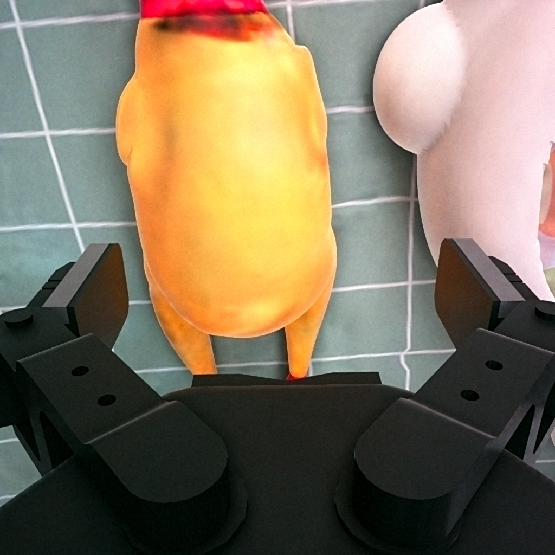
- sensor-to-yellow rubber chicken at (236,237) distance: 16.8 centimetres
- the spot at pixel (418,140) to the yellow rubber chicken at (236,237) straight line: 8.0 centimetres
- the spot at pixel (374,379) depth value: 9.1 centimetres
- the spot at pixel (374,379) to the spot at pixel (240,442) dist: 2.6 centimetres
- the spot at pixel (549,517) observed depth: 6.5 centimetres
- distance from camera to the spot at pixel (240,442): 7.7 centimetres
